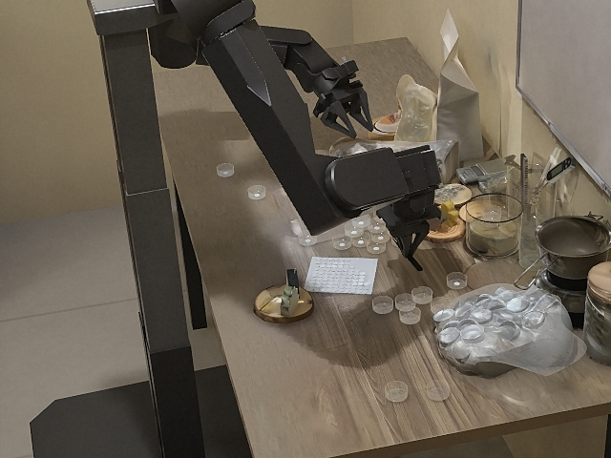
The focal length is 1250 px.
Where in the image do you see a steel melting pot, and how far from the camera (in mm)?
(569,243), 2174 mm

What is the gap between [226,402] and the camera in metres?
2.774

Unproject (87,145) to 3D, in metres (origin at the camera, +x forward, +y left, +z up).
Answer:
(3.918, 0.686, 0.263)

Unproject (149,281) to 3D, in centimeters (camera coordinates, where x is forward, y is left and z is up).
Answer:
(228.3, 28.6, -9.7)

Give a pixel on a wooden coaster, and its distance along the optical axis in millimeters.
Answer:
[265, 304], 2220 millimeters

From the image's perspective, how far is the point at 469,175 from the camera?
2567mm

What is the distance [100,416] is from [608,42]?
1.395 meters

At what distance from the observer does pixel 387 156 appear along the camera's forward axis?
1966 millimetres

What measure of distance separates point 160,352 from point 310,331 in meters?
0.353

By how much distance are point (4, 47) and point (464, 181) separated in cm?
173.0

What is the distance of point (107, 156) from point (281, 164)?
84.69 inches

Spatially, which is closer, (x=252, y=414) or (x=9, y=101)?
(x=252, y=414)

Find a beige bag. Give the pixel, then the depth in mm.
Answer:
(461, 123), 2592 mm

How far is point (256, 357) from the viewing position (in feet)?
6.924

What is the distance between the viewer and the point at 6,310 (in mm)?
3575

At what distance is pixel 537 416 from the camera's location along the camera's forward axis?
1.942 metres

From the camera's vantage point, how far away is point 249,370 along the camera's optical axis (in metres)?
2.080

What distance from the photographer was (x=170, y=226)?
7.336ft

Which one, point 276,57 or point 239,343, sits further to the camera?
point 239,343
